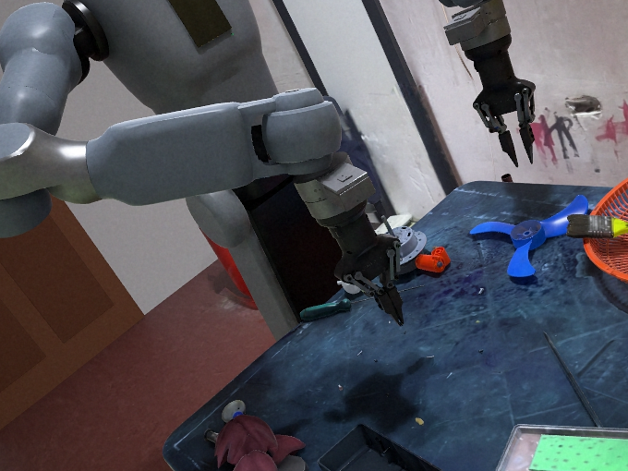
**how far away is pixel 206,158 from the camera in this shot
Give it in centimetres. Format: JSON**
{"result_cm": 75.4}

**Depth estimate for pixel 258,283, please. Give it in centimetres. Format: JSON**
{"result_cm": 130.7}

**Say whether the paint brush near 587,223 is located less than 200 centimetres from the camera that shot this. Format: JSON**
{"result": true}

**Distance from the grey fan motor near 407,259 to the paint brush near 587,223 in centimetres? Format: JSON**
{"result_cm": 29.3}

**Next, the distance between pixel 258,283 and pixel 173,13. Give it in centimetres. Format: JSON**
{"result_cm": 53.2}

**I need the actual distance from pixel 46,70 to pixel 206,158, not the on-screen one. Give it in centimetres. Format: JSON**
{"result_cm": 32.7}

**Identify whichever of pixel 406,217 and the grey fan motor near 407,259 lies farther from the camera. Format: JSON**
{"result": "pixel 406,217"}

**I'm trying to tell which is farther from the camera, pixel 46,70 or pixel 206,84. Format: JSON**
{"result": "pixel 206,84"}

